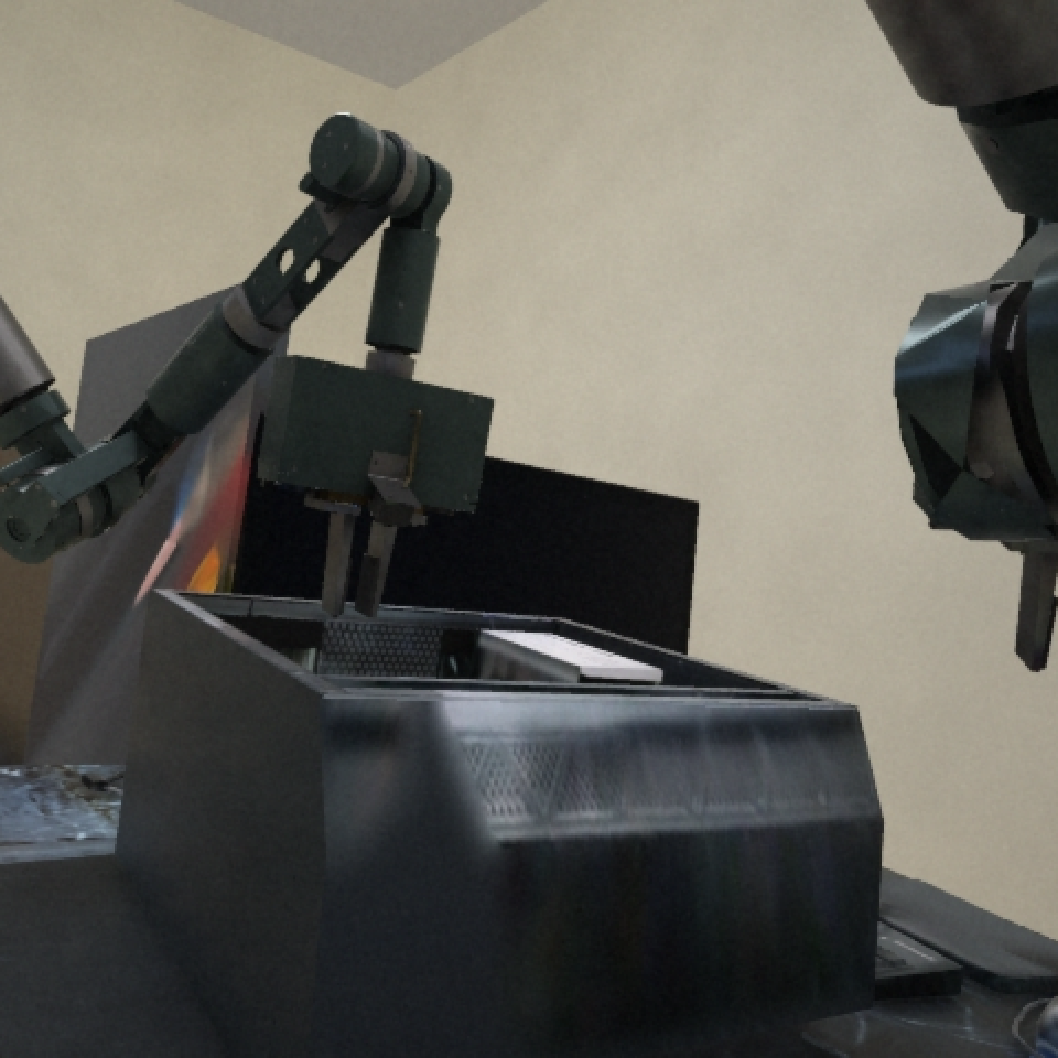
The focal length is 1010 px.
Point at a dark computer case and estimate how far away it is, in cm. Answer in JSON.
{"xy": [274, 805], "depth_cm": 47.3}
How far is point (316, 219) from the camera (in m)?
0.681
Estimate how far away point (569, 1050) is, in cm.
48.4
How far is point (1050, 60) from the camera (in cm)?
14.0
